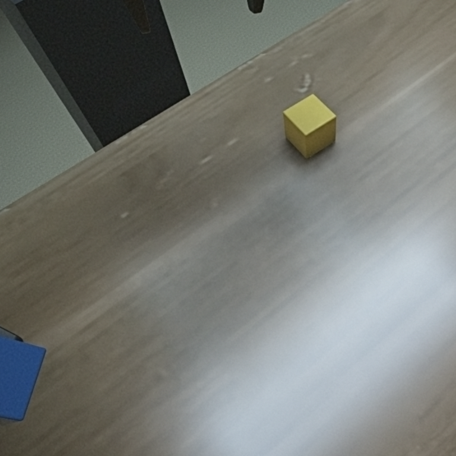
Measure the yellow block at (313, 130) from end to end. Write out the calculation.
Actual span: about 3.7 cm
Opposite edges: (296, 103), (324, 147)
Span in pixels = sqrt((324 - 296)^2 + (147 - 103)^2) = 52 px
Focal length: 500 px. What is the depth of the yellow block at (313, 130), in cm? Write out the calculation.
Distance = focal length * actual span / span in pixels = 500 * 3.7 / 52 = 35.6 cm
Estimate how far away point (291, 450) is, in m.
0.269
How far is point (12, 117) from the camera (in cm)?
139.6
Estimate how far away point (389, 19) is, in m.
0.428
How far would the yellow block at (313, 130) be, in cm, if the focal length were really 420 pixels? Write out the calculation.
Distance = focal length * actual span / span in pixels = 420 * 3.7 / 52 = 29.9 cm
